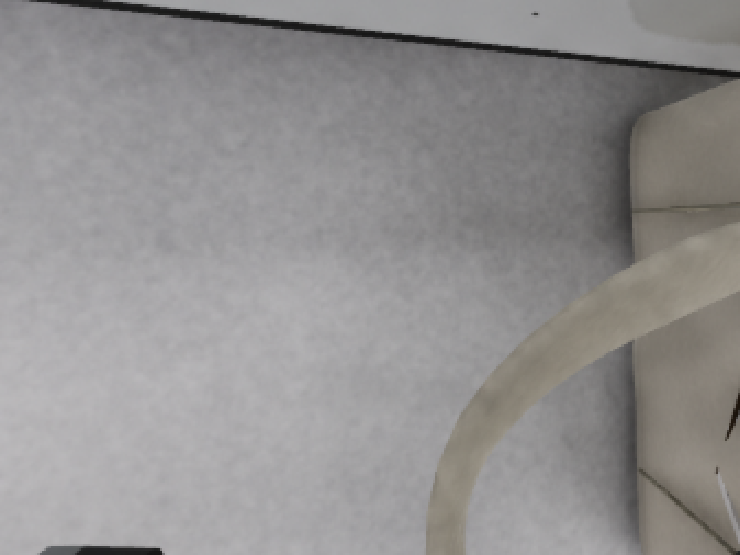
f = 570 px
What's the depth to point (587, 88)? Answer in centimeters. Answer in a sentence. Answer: It's roughly 26.9 centimetres from the lens.
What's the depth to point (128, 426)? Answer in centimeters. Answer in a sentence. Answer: It's roughly 23.6 centimetres from the lens.
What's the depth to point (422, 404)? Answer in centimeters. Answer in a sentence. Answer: It's roughly 26.2 centimetres from the lens.
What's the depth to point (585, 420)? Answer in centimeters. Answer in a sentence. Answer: It's roughly 28.2 centimetres from the lens.
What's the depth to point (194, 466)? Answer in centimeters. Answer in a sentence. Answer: It's roughly 24.3 centimetres from the lens.
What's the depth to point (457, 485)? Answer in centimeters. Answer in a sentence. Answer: It's roughly 9.1 centimetres from the lens.
